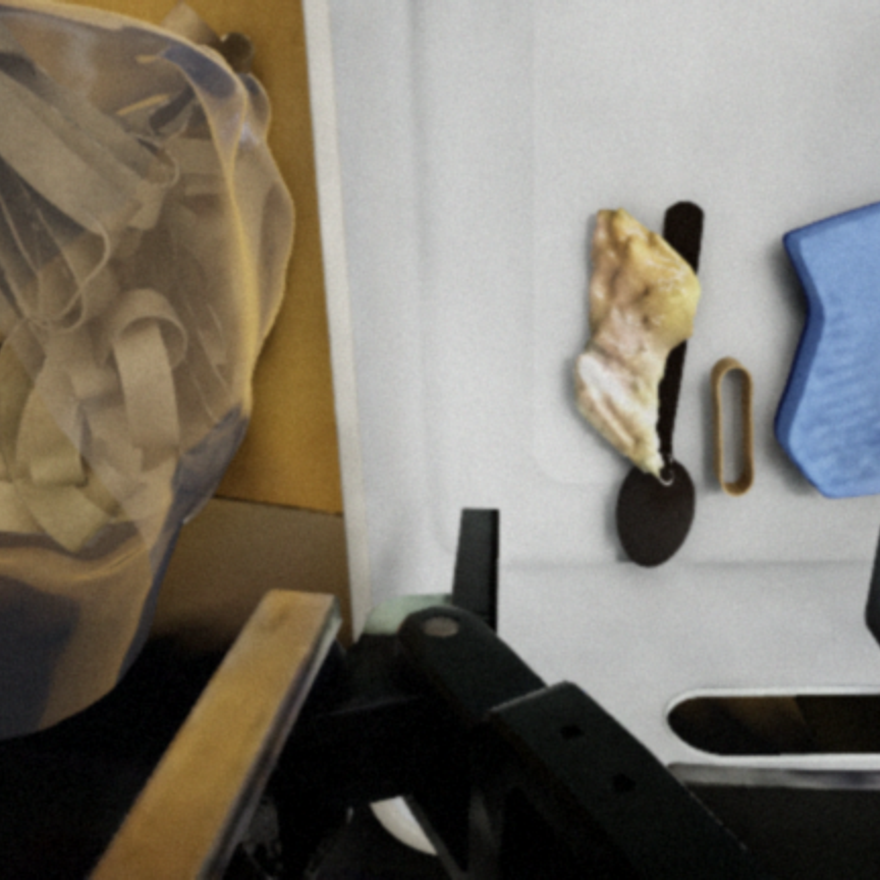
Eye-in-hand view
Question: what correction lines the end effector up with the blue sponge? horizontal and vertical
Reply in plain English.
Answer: 9.9 centimeters to the right and 0.1 centimeters up in the tool frame.

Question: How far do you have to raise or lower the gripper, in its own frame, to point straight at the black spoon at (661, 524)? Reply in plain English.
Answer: The up/down move of the end effector in its own frame that lines it up with the black spoon at (661, 524) is 8.4 centimeters down.

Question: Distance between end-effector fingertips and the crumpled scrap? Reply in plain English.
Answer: 19.0 centimeters, roughly.

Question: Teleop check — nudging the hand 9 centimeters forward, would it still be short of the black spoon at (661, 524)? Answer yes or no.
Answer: Yes.

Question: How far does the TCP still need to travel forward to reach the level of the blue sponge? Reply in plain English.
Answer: The blue sponge: 18.2 centimeters.

